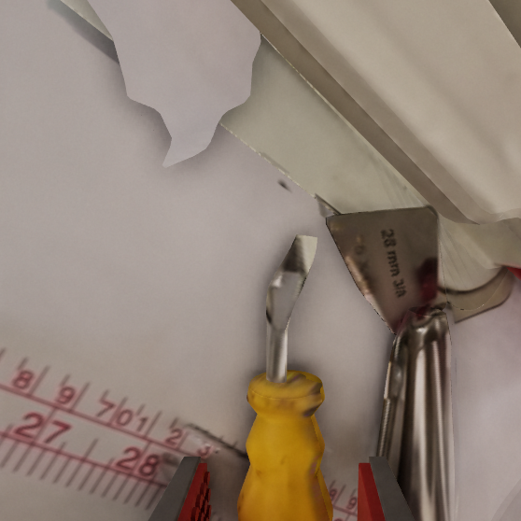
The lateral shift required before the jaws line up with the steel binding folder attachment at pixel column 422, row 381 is four centimetres to the right.
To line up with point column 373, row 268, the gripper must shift right.
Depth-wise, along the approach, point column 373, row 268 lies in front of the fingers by two centimetres.
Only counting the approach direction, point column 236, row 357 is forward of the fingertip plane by one centimetre.
